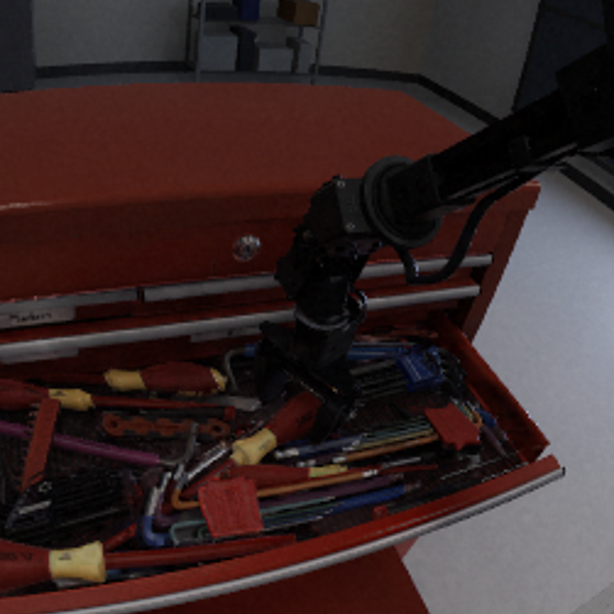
Question: How far away does the red bit holder at (x=45, y=429) sit from the point where this was shot? Answer in cm.
Answer: ~38.4 cm

Question: Guess how far the open tool drawer at (x=231, y=573) is from the lens. Answer in cm.
Answer: ~31.8 cm

Question: Ranking the spot at pixel (x=519, y=390) and the closed drawer at (x=121, y=331) by distance from the camera, which comes out farther?
Answer: the spot at pixel (x=519, y=390)

Question: Report the point-to-point distance between the red bit holder at (x=45, y=429) and the open tool drawer at (x=231, y=573). Answer in cm.
Answer: ~18.7 cm

Question: Distance between the closed drawer at (x=121, y=331) and the spot at pixel (x=15, y=253) please
Answer in cm.
Answer: ~10.2 cm

Question: What depth would a depth sensor at the camera report for the spot at pixel (x=64, y=209)? Answer in cm.
Answer: ~31.3 cm

Question: distance camera the spot at pixel (x=563, y=549)
Answer in cm.
Answer: ~129.4 cm

